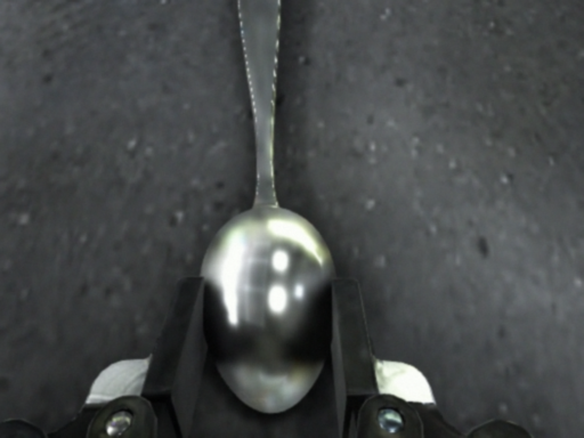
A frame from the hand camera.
The spot at pixel (194,226) or the silver spoon at (258,331), which one's closer?
The silver spoon at (258,331)

How much distance separates the camera from the spot at pixel (200,335)?
4.3 inches

How distant is the spot at pixel (283,46) from the silver spoon at (258,331)?
4.4 inches

The spot at pixel (194,226) and the spot at pixel (153,112): distance?
1.9 inches

I want to know how far the spot at pixel (30,83) is from the camera.
6.0 inches

